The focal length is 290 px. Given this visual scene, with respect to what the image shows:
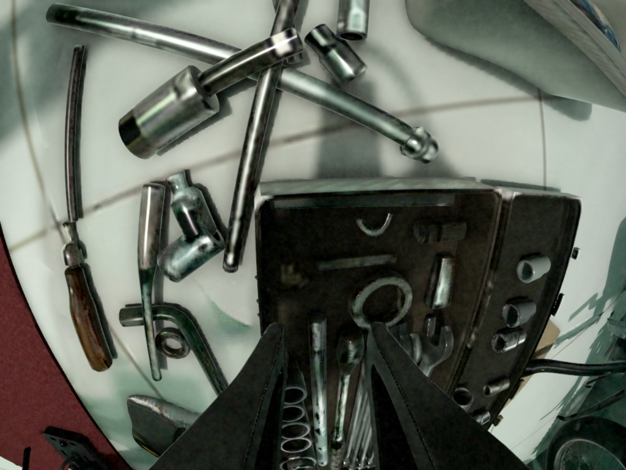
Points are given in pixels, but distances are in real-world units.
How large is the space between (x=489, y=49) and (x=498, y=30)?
0.148 ft

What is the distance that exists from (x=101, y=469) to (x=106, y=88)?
44.6 centimetres

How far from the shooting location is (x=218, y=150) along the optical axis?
0.567ft

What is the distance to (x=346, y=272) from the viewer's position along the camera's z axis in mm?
216

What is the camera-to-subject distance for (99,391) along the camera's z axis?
21.5 centimetres

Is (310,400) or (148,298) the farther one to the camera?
(310,400)

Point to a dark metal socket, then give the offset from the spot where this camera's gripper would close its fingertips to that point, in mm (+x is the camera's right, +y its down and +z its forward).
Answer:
(329, 50), offset (5, -141, 50)

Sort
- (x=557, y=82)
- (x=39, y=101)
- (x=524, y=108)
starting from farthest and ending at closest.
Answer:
(x=524, y=108)
(x=557, y=82)
(x=39, y=101)

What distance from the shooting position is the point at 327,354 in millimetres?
240

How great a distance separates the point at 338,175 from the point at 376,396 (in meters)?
0.14

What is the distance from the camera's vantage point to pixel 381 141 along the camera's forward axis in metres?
0.19

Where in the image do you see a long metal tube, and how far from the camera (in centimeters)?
(123, 29), 11.9 centimeters

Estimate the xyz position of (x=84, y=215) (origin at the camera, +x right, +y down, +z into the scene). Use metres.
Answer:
(-0.163, -0.014, 0.165)

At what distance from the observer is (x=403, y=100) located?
18.4 centimetres

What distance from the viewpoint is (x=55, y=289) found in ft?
0.57

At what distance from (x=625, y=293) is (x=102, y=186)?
967 millimetres

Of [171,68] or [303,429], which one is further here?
[303,429]

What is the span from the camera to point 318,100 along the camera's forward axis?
16.5cm

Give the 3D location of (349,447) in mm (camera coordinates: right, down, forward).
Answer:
(43, 248, 281)
